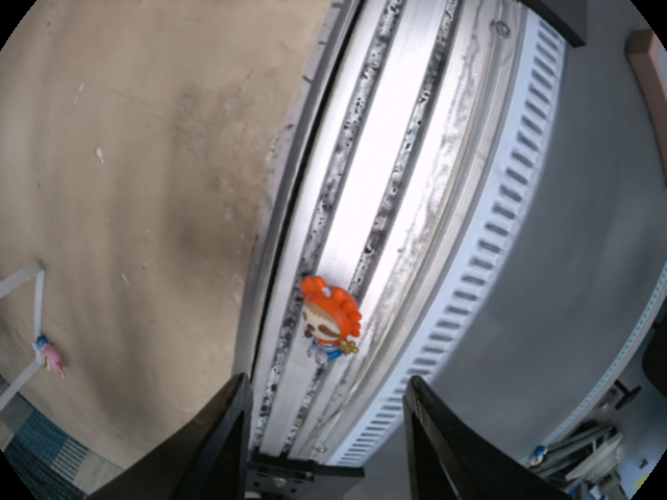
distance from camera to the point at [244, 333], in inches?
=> Roughly 6.0 in.
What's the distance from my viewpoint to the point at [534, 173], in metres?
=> Roughly 0.122 m.
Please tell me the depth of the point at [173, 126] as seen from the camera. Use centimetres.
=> Roughly 10.8 cm.
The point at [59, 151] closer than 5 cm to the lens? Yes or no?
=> No.
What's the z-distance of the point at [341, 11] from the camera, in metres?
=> Roughly 0.093 m.
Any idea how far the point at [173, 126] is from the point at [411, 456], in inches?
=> Roughly 7.1 in.
